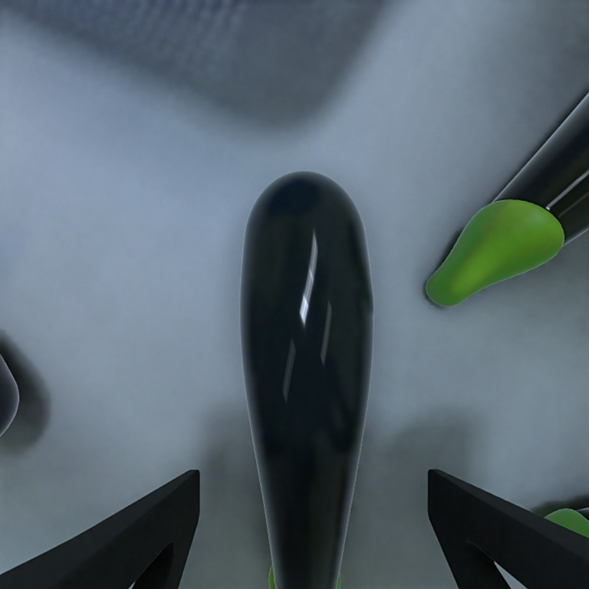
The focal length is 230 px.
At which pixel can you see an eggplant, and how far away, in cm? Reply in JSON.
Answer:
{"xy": [558, 168], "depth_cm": 6.7}

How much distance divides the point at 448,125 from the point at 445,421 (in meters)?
0.12

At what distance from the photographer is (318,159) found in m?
0.10

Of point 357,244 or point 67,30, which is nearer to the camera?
point 357,244

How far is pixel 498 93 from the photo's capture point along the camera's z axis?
9.3cm

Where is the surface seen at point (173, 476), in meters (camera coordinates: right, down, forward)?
(-0.056, 0.085, 0.109)

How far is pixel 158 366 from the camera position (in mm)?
110

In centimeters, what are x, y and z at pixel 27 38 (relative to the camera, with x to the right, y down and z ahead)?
(-13.5, -13.0, 11.8)

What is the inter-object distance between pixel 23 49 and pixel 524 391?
0.28 metres

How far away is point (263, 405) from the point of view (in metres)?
0.07

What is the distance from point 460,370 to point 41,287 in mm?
199

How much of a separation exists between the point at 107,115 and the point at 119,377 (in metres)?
0.13

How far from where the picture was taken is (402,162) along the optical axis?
97 mm

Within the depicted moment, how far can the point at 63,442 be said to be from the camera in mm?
116

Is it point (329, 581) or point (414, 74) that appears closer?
point (329, 581)

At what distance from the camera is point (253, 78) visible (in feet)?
0.34

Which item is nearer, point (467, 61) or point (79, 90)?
point (467, 61)

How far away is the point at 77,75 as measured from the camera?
0.377 ft
